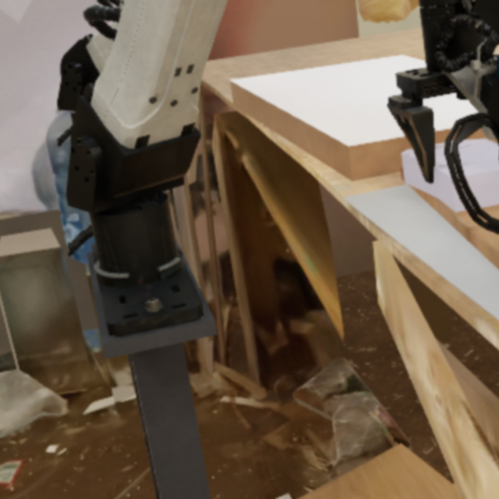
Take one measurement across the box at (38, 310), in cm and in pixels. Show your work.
Real size ≈ 40.5 cm
Opposite edges: (21, 233), (56, 385)
Size in the image = √((56 - 21)² + (385 - 233)²) = 156 px
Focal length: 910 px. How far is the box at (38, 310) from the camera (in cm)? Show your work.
Depth = focal length · real size / size in the image = 910 · 40.5 / 156 = 236.2 cm
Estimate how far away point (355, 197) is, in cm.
91.8
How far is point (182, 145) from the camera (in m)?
0.662
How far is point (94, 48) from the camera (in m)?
1.044
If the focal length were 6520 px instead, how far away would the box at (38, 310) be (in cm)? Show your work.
Depth = focal length · real size / size in the image = 6520 · 40.5 / 156 = 1692.7 cm
